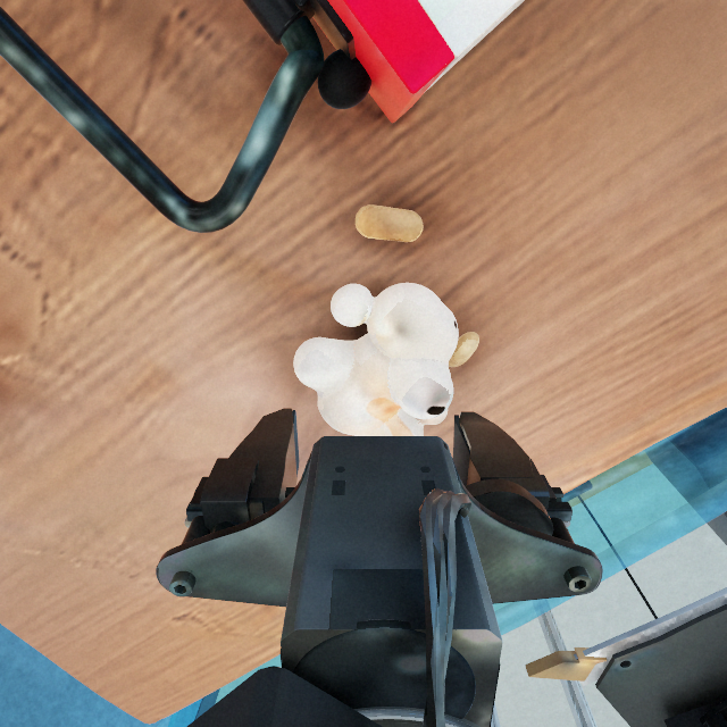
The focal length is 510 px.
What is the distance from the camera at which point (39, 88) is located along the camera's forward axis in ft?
0.39

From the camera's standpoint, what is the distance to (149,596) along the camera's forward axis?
24.3 cm

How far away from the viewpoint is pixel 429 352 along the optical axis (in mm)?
163

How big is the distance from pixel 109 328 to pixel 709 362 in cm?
22.6

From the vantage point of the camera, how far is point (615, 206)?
0.559ft

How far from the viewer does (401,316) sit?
161mm

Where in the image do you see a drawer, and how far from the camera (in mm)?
(397, 76), 82 mm

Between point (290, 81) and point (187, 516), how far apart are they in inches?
4.30

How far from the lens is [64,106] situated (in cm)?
11.9

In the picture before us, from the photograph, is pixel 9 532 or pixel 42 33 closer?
pixel 42 33

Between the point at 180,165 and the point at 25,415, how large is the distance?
120mm

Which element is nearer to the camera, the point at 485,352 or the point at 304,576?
the point at 304,576

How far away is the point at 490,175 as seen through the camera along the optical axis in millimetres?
167

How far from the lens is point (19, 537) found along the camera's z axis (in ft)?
0.75

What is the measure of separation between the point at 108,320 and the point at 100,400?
35 millimetres

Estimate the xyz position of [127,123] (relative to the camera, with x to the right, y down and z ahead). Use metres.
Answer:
(-0.075, -0.076, 0.161)

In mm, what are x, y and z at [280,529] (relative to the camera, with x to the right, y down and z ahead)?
(-18, 37, 112)

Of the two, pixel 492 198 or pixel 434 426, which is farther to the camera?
pixel 434 426
